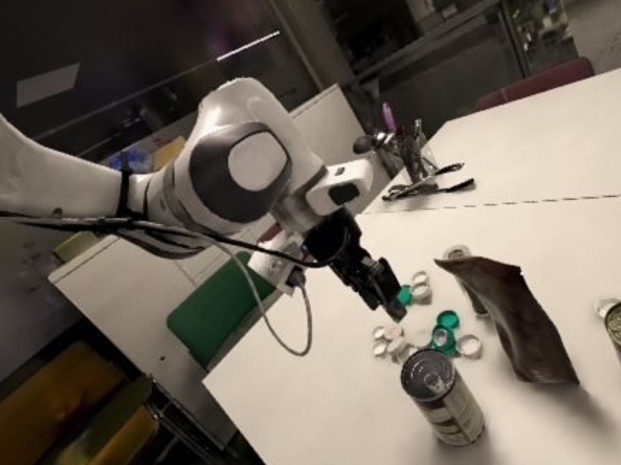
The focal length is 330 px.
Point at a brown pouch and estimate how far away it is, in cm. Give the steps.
Pixel: (495, 281)
Endpoints: (470, 256), (560, 381)
Size in pixels = √((560 - 470)² + (381 - 256)²) = 154 px
Real size ≈ 19.9 cm
Distance from the camera = focal length × real size / size in pixels = 330 × 19.9 / 154 = 42.6 cm
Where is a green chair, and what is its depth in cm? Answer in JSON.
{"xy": [197, 331], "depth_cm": 140.5}
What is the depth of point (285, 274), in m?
0.32
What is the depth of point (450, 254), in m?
0.57
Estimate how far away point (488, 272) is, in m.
0.41
